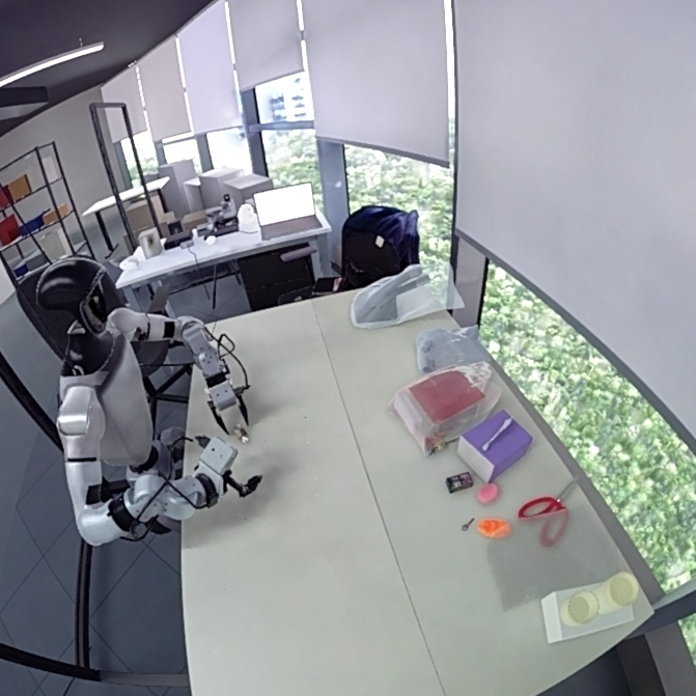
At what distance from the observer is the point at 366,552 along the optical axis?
0.578 meters

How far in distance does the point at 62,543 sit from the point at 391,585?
5.909ft

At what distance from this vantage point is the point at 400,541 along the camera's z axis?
1.926 ft

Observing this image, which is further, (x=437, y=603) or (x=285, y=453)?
(x=285, y=453)

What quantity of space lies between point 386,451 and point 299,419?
0.222 m

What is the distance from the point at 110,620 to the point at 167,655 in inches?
12.81

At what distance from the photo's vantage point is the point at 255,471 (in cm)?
73.3

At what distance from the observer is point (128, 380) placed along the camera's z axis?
0.642 meters

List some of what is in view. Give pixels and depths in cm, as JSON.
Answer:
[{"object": "clear plastic bag", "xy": [456, 390], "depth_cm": 73.2}]

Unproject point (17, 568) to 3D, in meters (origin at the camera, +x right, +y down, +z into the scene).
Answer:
(-1.776, 1.163, 1.096)

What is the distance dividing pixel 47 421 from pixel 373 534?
1352 millimetres

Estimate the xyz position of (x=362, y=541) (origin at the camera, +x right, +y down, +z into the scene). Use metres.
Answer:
(0.026, 0.352, 0.595)

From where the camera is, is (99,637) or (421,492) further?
(99,637)

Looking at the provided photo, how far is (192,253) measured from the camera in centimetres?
184.4

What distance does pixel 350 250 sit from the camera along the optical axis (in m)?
1.882

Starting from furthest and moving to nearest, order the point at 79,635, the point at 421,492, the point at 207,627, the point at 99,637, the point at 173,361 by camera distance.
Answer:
the point at 173,361 → the point at 99,637 → the point at 79,635 → the point at 421,492 → the point at 207,627

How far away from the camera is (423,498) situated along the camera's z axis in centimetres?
65.0

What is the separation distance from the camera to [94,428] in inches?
19.83
